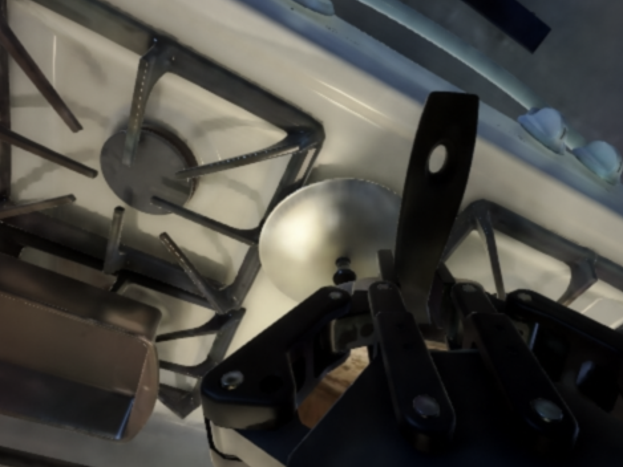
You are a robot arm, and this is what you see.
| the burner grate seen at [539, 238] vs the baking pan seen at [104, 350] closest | burner grate |
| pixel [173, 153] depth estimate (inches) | 11.5 |
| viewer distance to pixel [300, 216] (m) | 0.280 |
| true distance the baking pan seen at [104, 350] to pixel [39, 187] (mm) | 191 |
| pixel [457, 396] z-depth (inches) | 3.1 |
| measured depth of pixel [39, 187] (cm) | 35.5 |
